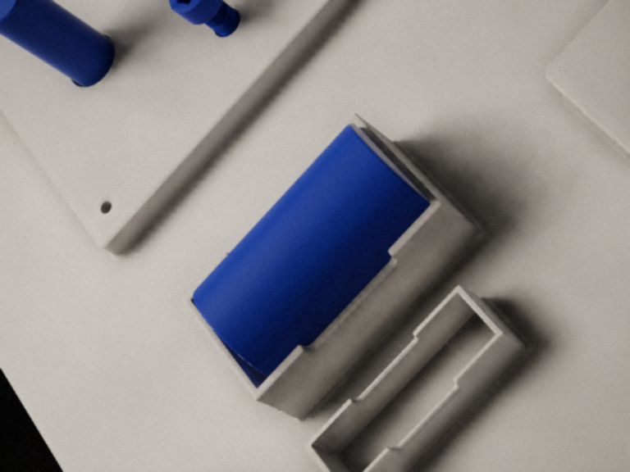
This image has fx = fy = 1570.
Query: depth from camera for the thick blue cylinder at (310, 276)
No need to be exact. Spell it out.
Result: thirty-seven centimetres
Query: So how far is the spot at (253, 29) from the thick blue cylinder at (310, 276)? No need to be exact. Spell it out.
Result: ten centimetres
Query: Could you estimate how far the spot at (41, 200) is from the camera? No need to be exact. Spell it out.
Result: forty-seven centimetres
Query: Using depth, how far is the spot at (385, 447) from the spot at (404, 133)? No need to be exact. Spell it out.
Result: eight centimetres
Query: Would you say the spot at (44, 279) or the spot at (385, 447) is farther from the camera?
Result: the spot at (44, 279)
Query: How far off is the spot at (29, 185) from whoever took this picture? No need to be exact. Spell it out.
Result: forty-eight centimetres
